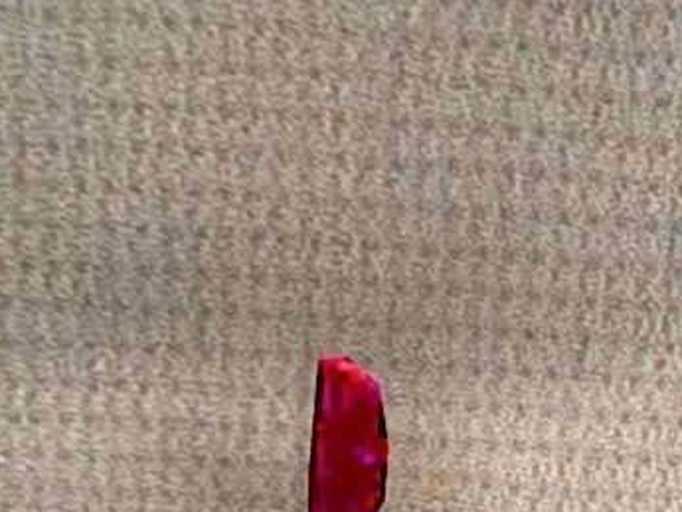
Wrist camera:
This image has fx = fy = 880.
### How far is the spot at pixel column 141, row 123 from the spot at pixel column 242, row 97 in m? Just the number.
0.028

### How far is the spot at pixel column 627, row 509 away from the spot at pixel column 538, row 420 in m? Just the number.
0.039

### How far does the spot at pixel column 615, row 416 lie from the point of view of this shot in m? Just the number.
0.248

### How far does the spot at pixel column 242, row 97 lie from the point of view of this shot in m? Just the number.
0.244

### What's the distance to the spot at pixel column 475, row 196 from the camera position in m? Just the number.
0.243

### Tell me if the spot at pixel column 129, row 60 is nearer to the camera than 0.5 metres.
yes

